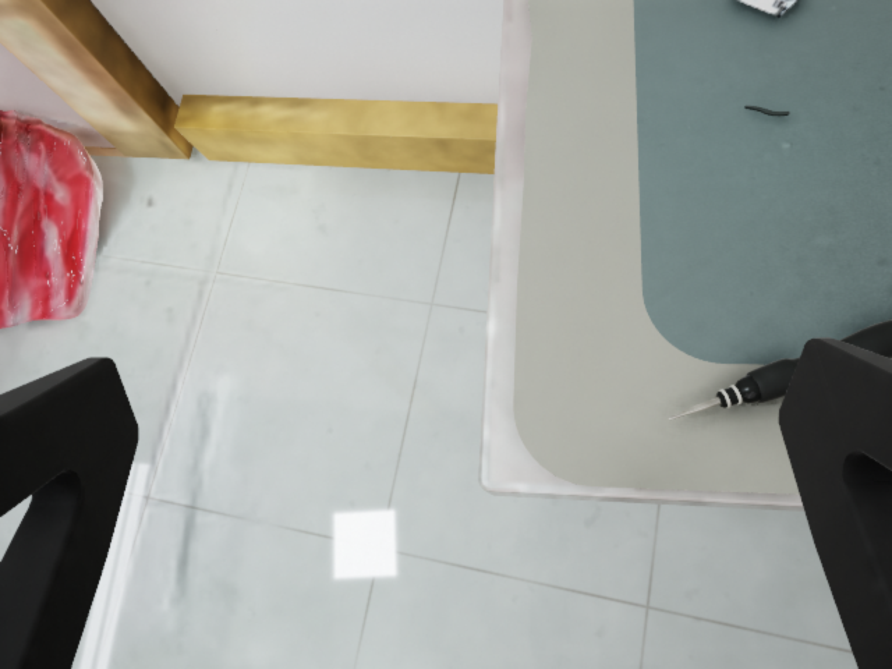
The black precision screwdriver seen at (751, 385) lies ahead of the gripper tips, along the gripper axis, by 12.6 cm.
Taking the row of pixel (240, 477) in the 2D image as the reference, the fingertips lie above it.
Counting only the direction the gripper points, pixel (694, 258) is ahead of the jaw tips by 18.0 cm.
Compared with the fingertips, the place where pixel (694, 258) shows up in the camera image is higher.
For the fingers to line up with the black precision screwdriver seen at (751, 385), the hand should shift 11.5 cm to the right.
